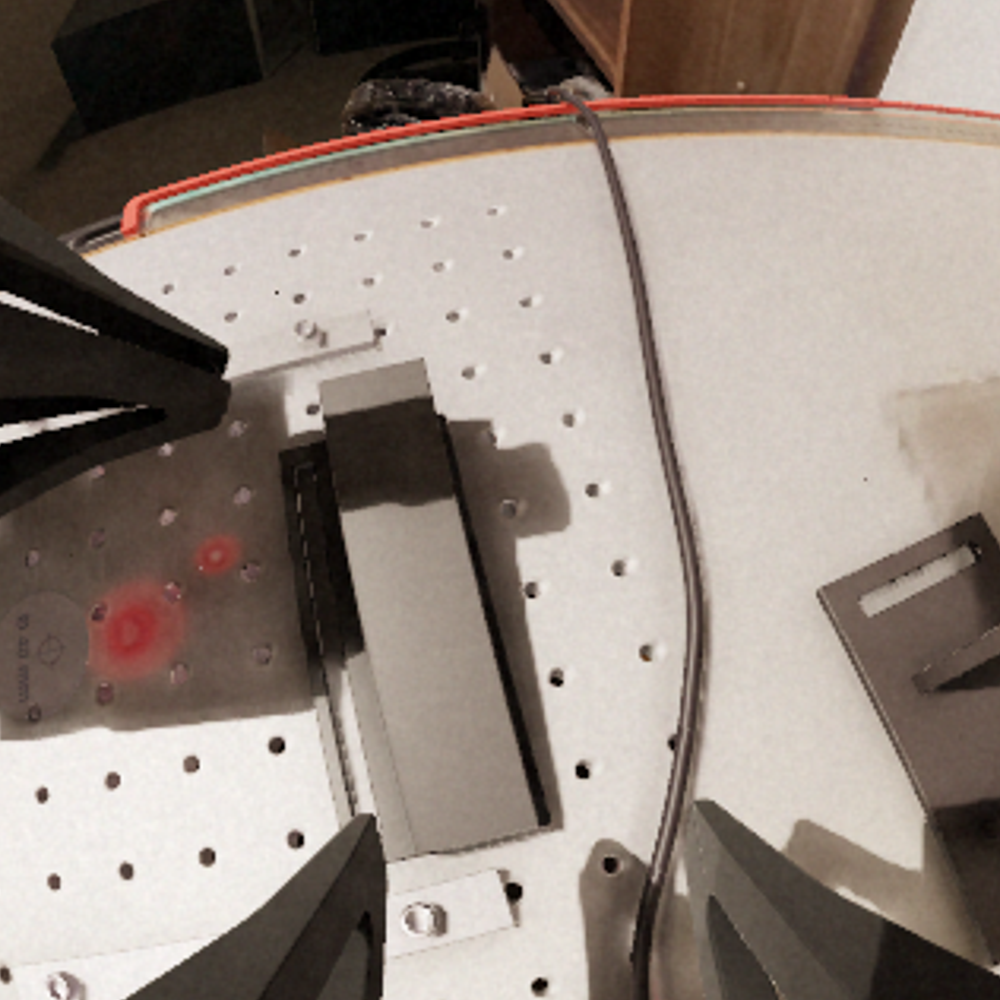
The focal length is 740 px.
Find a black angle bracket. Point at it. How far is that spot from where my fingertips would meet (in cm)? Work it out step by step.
Where the fingertips would meet: at (534, 840), depth ≈ 10.8 cm
Black angle bracket: at (400, 574), depth ≈ 17.5 cm
Forward = object depth - fingertip depth = 17.5 - 10.8 = 6.7 cm
Right of the fingertips ≈ -3.3 cm
Down from the fingertips ≈ -4.2 cm
Total distance = sqrt(forward^2 + right^2 + down^2) = sqrt(6.7^2 + (-3.3)^2 + (-4.2)^2) = 8.6 cm
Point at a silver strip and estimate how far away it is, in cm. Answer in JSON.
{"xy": [343, 337], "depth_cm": 22.4}
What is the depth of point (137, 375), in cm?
13.3
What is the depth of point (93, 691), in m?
0.18
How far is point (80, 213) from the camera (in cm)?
138.8
